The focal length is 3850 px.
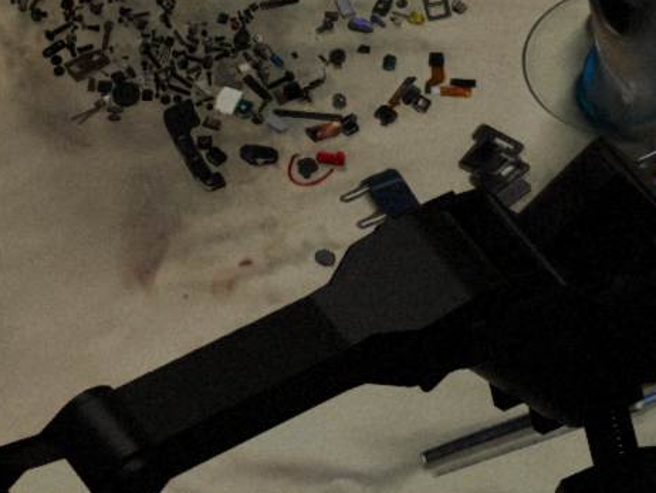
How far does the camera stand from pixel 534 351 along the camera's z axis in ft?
6.236

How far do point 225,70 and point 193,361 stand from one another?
61.7 cm

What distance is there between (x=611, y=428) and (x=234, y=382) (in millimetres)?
270

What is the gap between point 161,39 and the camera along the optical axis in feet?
7.868

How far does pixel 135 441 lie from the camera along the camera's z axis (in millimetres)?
1758

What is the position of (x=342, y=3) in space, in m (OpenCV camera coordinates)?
(0.009, -0.152, 2.408)

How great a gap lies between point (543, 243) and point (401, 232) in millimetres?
76

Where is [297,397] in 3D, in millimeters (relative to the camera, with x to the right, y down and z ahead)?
(-14, 70, 1807)

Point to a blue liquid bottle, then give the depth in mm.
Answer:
(646, 76), 2313 mm

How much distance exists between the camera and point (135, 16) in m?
2.410

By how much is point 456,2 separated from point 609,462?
1.738 feet

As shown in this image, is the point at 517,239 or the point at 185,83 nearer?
the point at 517,239

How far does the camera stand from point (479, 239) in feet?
6.164

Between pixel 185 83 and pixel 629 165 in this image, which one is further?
pixel 185 83

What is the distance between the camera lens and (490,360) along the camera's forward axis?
1.891 metres

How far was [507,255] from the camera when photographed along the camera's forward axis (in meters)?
1.869

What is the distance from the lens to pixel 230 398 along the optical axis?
5.844ft
